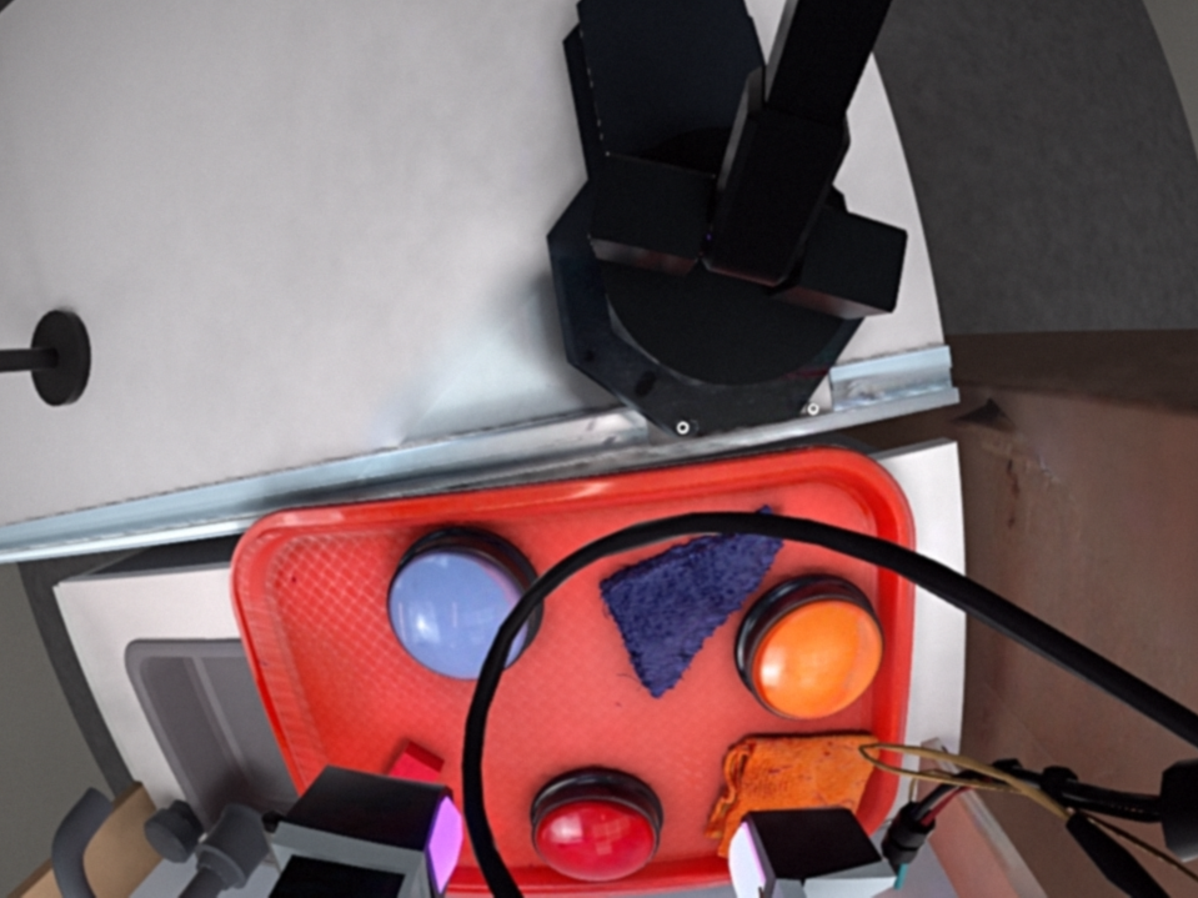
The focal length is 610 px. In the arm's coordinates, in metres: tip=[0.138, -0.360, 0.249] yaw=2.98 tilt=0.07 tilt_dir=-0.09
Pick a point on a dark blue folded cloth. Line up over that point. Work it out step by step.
Dark blue folded cloth: at (676, 595)
Where the gripper would land: (619, 560)
Offset right in the picture ≈ 0.029 m
Offset up in the picture ≈ -0.015 m
Picture right, in the arm's axes = (cos(yaw), sin(yaw)) = (cos(2.98), sin(2.98)) = (-0.987, 0.161)
Picture up, in the arm's axes = (-sin(yaw), cos(yaw)) = (-0.161, -0.987)
Move = offset right × picture right + offset up × picture up = 0.029 × (-0.987, 0.161) + (-0.015) × (-0.161, -0.987) = (-0.026, 0.019) m
Goal = tip + move = (0.138, -0.360) + (-0.026, 0.019) = (0.112, -0.341) m
Distance to move = √((-0.026)² + 0.019²) = 0.032 m
Lined up before the move (within 0.02 m)? 0.032 ≥ 0.02, so no
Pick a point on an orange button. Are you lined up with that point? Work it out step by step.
Orange button: at (801, 647)
Where the gripper would land: (619, 560)
Offset right in the picture ≈ 0.090 m
Offset up in the picture ≈ -0.034 m
Picture right, in the arm's axes = (cos(yaw), sin(yaw)) = (cos(2.98), sin(2.98)) = (-0.987, 0.161)
Picture up, in the arm's axes = (-sin(yaw), cos(yaw)) = (-0.161, -0.987)
Move = offset right × picture right + offset up × picture up = 0.090 × (-0.987, 0.161) + (-0.034) × (-0.161, -0.987) = (-0.083, 0.048) m
Goal = tip + move = (0.138, -0.360) + (-0.083, 0.048) = (0.055, -0.312) m
Distance to move = √((-0.083)² + 0.048²) = 0.096 m
Lined up (within 0.02 m)? 0.096 ≥ 0.02, so no
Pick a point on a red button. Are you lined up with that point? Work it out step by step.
Red button: at (615, 806)
Where the gripper would land: (619, 560)
Offset right in the picture ≈ 0.001 m
Offset up in the picture ≈ -0.140 m
Picture right, in the arm's axes = (cos(yaw), sin(yaw)) = (cos(2.98), sin(2.98)) = (-0.987, 0.161)
Picture up, in the arm's axes = (-sin(yaw), cos(yaw)) = (-0.161, -0.987)
Move = offset right × picture right + offset up × picture up = 0.001 × (-0.987, 0.161) + (-0.140) × (-0.161, -0.987) = (0.022, 0.138) m
Goal = tip + move = (0.138, -0.360) + (0.022, 0.138) = (0.160, -0.222) m
Distance to move = √(0.022² + 0.138²) = 0.140 m
Lined up (within 0.02 m)? 0.140 ≥ 0.02, so no
